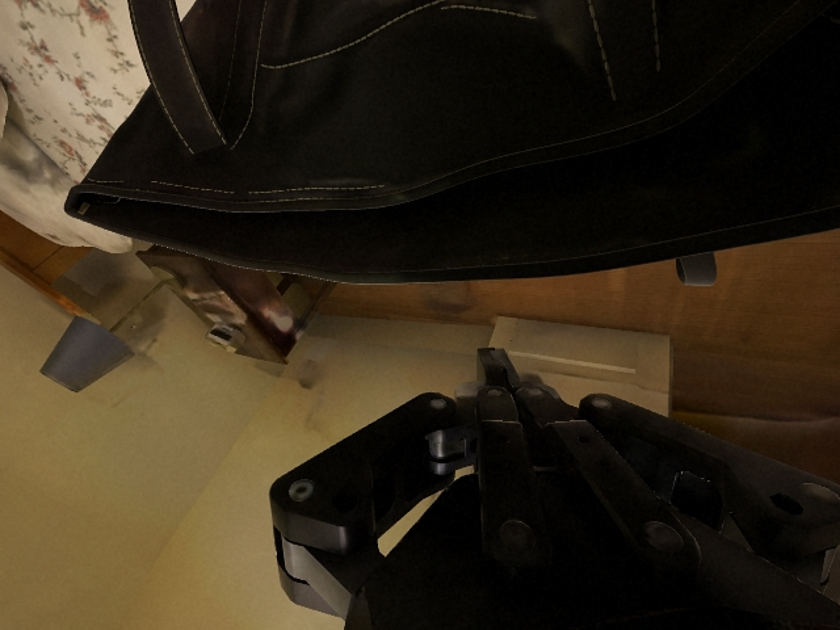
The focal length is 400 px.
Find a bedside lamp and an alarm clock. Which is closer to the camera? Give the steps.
Bedside lamp: at (80, 355), depth ≈ 118.2 cm
Alarm clock: at (218, 339), depth ≈ 157.0 cm
Comparison: 118.2 < 157.0
Closer: bedside lamp
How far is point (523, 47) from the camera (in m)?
0.17
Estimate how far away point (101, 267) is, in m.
1.47
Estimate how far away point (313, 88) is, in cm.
23.1
